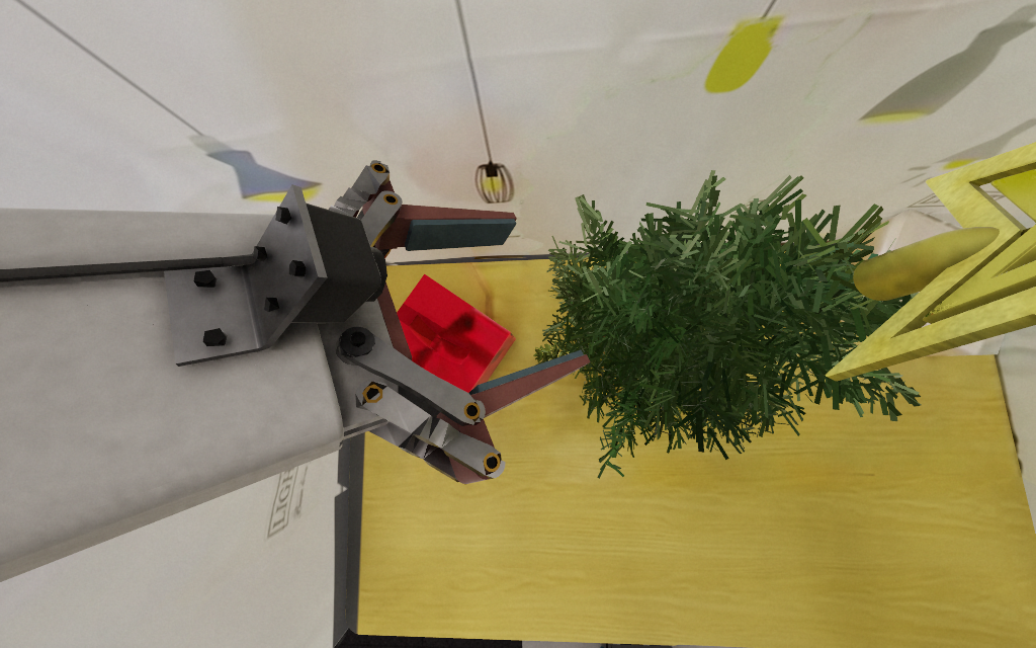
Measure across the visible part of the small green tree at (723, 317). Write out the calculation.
Physical size ≈ 19.1 cm
Edges: (700, 189), (747, 441)
Size in the image = √((747 - 700)² + (441 - 189)²) = 256 px
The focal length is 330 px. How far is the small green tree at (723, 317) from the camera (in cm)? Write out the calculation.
Depth = focal length × physical size / size in the image = 330 × 19.1 / 256 = 24.6 cm
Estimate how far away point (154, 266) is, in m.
0.084
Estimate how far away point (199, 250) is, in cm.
9.5
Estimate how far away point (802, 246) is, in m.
0.182
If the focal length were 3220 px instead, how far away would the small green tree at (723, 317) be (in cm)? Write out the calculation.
Depth = focal length × physical size / size in the image = 3220 × 19.1 / 256 = 240.2 cm
